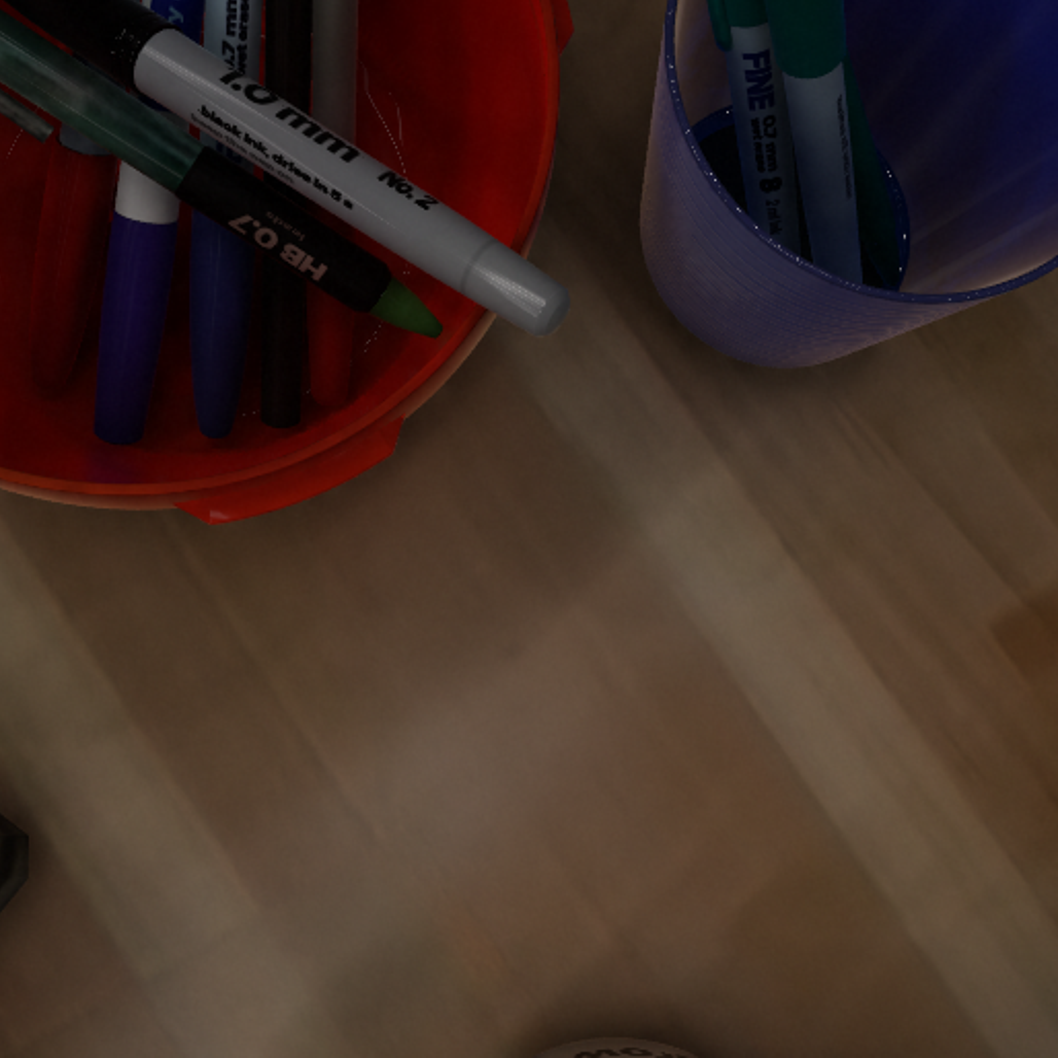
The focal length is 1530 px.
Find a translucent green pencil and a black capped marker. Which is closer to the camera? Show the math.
Translucent green pencil: at (173, 155), depth ≈ 26.9 cm
Black capped marker: at (344, 171), depth ≈ 24.2 cm
Compare the depths: 24.2 < 26.9
Closer: black capped marker
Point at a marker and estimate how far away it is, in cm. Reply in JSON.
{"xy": [836, 254], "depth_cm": 29.8}
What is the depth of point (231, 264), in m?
0.289
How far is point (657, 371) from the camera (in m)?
0.331
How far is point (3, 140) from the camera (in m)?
0.320
